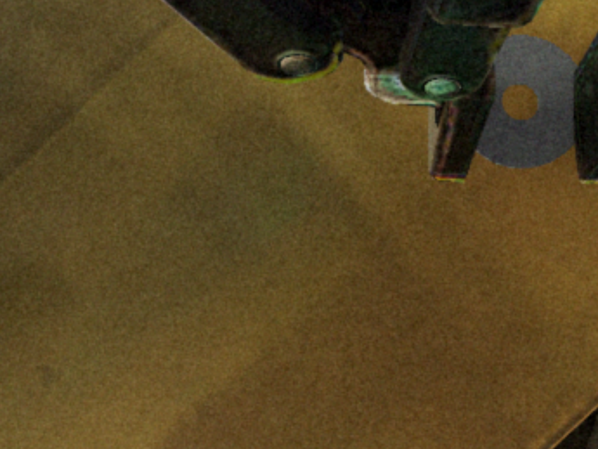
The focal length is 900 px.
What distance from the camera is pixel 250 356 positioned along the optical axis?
0.22 metres

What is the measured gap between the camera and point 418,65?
0.386 ft

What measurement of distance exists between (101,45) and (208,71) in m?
0.03

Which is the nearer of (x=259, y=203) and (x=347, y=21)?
(x=347, y=21)

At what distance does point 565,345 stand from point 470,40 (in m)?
0.13

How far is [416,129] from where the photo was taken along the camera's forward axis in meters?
0.22

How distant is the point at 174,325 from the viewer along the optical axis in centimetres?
22.4

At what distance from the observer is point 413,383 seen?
220 mm

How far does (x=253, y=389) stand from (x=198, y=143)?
0.06 metres

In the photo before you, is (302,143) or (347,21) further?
(302,143)

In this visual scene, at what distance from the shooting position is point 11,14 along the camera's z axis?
8.90 inches

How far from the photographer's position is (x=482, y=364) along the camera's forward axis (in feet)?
0.72

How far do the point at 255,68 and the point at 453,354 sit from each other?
0.12 metres

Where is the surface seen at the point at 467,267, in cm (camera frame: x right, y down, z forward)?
(4.1, 1.1, 22.0)

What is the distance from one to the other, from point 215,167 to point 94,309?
46 mm

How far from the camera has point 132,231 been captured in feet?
0.74

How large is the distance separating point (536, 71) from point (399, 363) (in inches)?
3.33

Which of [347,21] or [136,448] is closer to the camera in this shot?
[347,21]

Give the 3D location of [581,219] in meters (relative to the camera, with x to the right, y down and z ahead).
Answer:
(0.070, -0.001, 0.219)

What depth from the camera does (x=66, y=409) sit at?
0.23m

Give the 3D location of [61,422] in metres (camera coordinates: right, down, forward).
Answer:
(-0.058, 0.049, 0.225)
